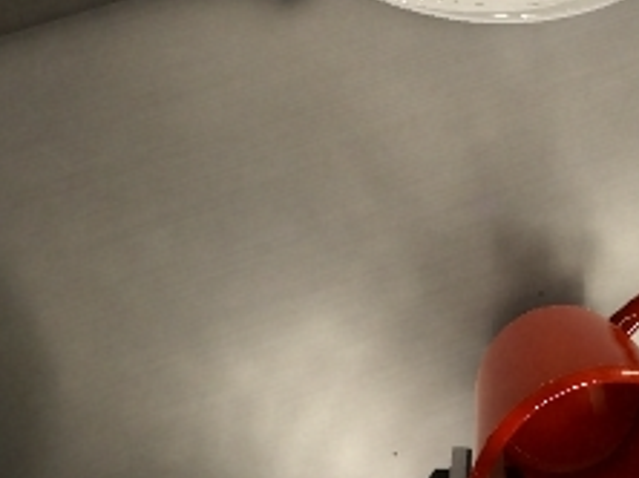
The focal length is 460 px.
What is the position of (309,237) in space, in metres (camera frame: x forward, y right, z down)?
(0.252, 0.003, -0.004)

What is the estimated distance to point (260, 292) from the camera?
263mm

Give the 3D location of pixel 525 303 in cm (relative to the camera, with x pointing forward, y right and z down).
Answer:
(22.3, 10.8, 3.3)

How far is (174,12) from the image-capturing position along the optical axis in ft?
0.84

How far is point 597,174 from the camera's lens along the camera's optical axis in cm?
20.1

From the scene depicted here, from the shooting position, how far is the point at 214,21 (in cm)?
25.0

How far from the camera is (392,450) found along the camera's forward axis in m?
0.26

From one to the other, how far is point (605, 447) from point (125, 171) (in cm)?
26.7

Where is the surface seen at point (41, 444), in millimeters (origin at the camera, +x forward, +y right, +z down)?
(306, -115, 90)

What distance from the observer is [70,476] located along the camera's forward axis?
305mm

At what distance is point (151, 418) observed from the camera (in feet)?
0.95

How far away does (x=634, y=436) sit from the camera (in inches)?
7.46

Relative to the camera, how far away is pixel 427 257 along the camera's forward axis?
0.23 metres
